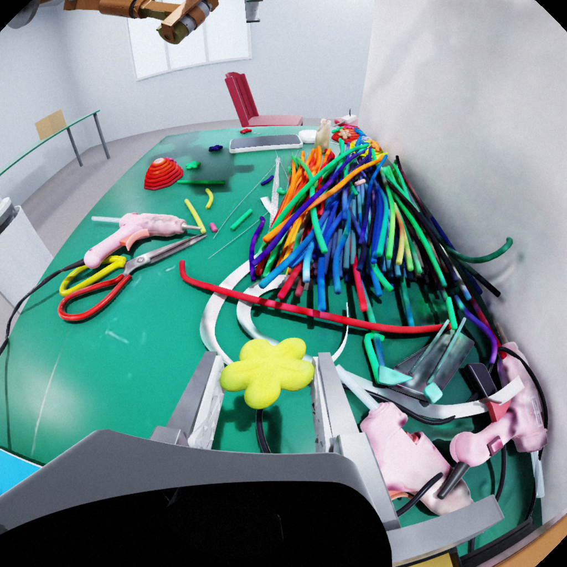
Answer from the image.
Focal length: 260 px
Prompt: Using depth, how far is the long green pipe cleaner located at (x=339, y=158) from the pink glue gun located at (x=526, y=438) (centimetres)? Digits only.
Response: 37.5

Prompt: What's the distance to the pink glue gun located at (x=526, y=438) from the camera position (centimetres)? Digits only.
Response: 11.4

Prompt: Where along the depth axis is the yellow foam flower located at (x=263, y=360), counting from the camera (centimetres)? Digits only.
Response: 8.7

Prompt: Less than 70 cm from the camera: is that where the long green pipe cleaner located at (x=339, y=158) is?
Response: yes

Prompt: Assess if pixel (x=479, y=408) is at a larger distance from the camera than pixel (x=348, y=306).
Response: no

